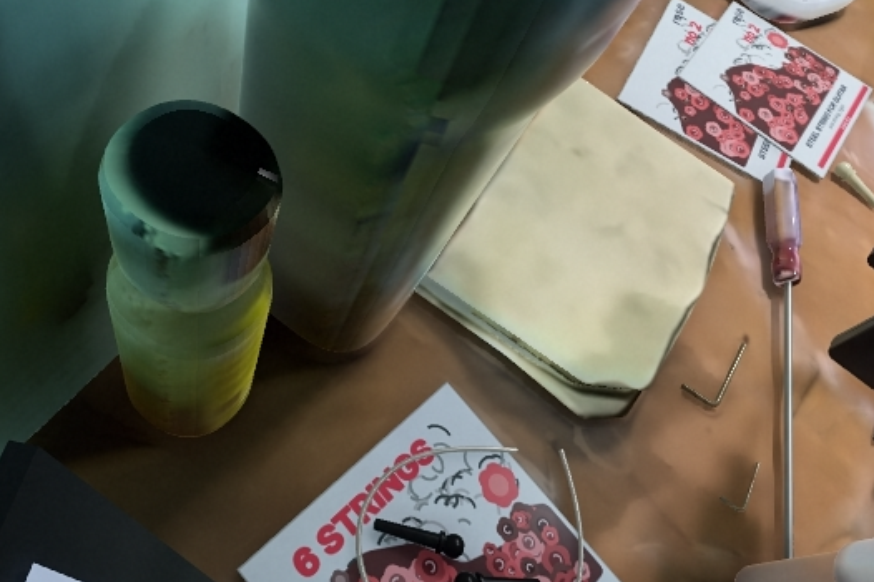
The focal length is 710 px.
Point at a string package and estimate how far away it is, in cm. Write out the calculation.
Position in the image: (766, 59)
Endpoints: (708, 36), (847, 134)
Span in pixels = √((847 - 708)² + (134 - 36)²) = 170 px
Physical span ≈ 9.0 cm
Distance from the camera = focal length · physical span / span in pixels = 710 · 9.0 / 170 = 37.6 cm
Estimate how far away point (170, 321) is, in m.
0.154
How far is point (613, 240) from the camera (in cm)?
29.5
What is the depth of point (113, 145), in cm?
12.6
